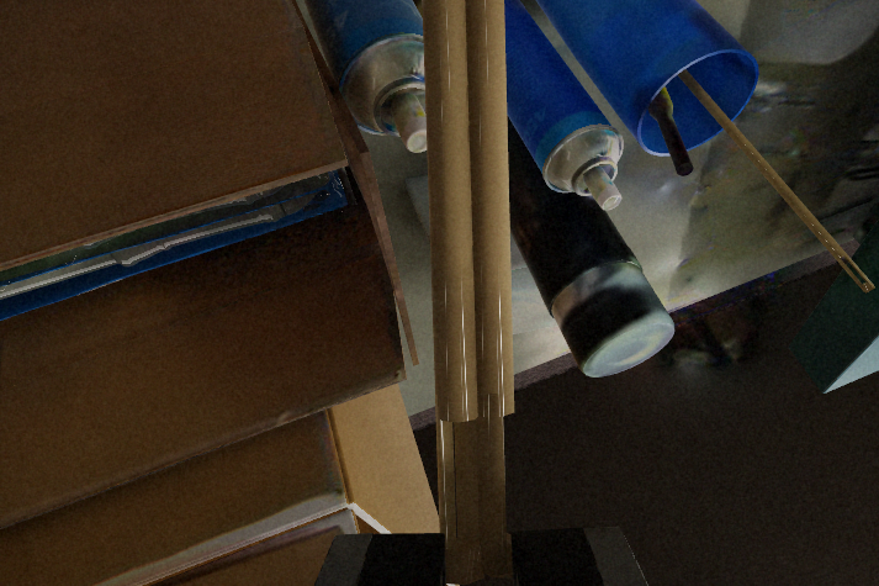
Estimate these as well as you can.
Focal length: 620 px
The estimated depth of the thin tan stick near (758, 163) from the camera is 13.9 in.
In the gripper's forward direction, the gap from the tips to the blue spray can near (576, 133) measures 10.5 in.
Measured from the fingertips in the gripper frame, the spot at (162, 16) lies 5.4 in left, 5.3 in up and 7.5 in forward.
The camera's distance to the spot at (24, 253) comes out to 7.9 in.
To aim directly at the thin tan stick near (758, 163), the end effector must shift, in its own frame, up.
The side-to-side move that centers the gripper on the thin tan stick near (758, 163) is 6.4 in right.
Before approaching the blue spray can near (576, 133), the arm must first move 2.3 in right and 3.7 in up.
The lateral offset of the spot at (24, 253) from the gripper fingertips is 5.7 in left.
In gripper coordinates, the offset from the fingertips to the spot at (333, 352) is 3.2 in left, 1.3 in down and 10.9 in forward.
